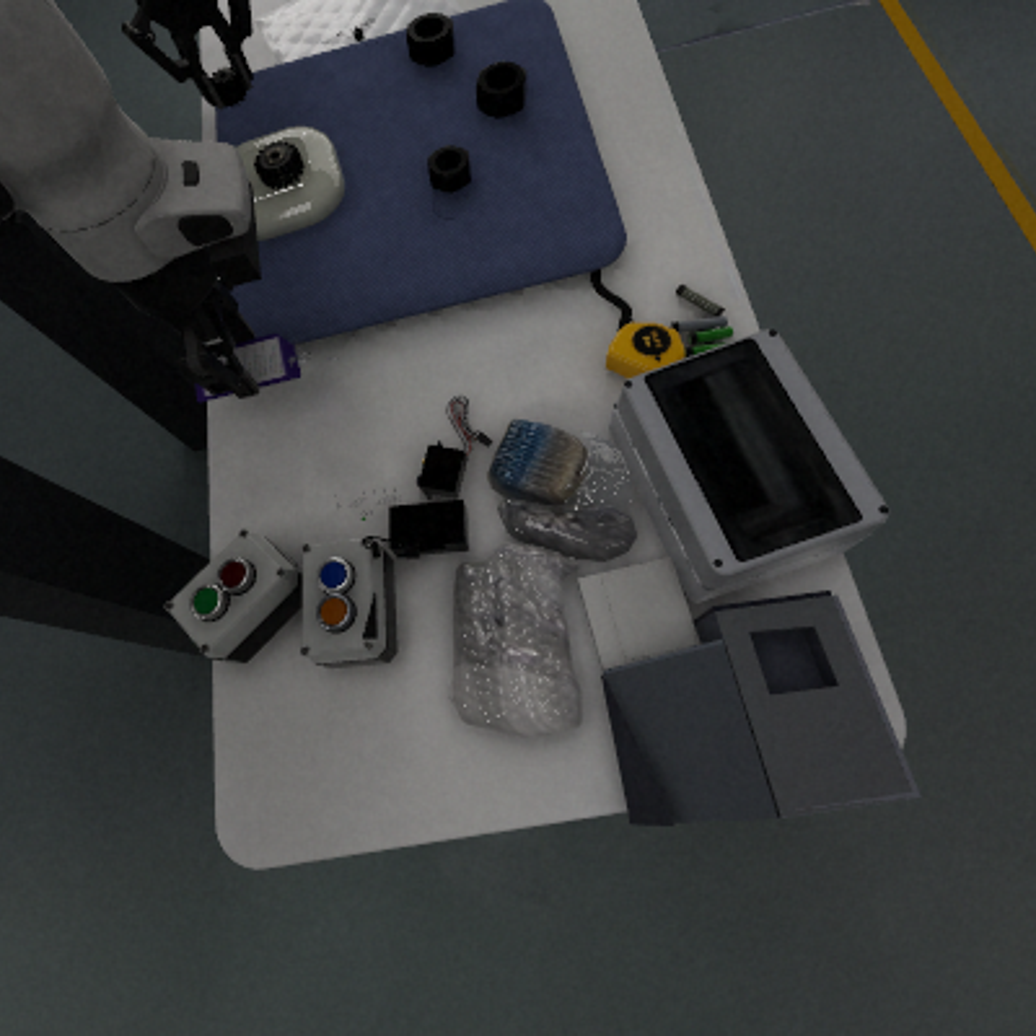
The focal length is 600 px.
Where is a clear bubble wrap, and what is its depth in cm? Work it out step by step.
Position in the image: (524, 698)
Edge pixels: (516, 543), (516, 734)
Apparent size = 734 - 543 = 191 px
Real size ≈ 16.1 cm
Depth = focal length · real size / apparent size = 600 · 16.1 / 191 = 50.6 cm
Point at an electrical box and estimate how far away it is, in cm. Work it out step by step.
Position in the image: (760, 441)
Edge pixels: (694, 355), (795, 569)
Apparent size = √((795 - 694)² + (569 - 355)²) = 237 px
Real size ≈ 19.3 cm
Depth = focal length · real size / apparent size = 600 · 19.3 / 237 = 48.9 cm
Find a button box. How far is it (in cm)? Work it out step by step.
Position in the image: (345, 594)
Edge pixels: (345, 541), (350, 667)
Apparent size = √((350 - 345)² + (667 - 541)²) = 126 px
Real size ≈ 10.6 cm
Depth = focal length · real size / apparent size = 600 · 10.6 / 126 = 50.5 cm
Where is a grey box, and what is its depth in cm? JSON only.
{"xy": [778, 742], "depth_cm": 42.1}
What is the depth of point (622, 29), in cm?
75.8
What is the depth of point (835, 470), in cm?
46.3
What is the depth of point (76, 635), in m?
1.38
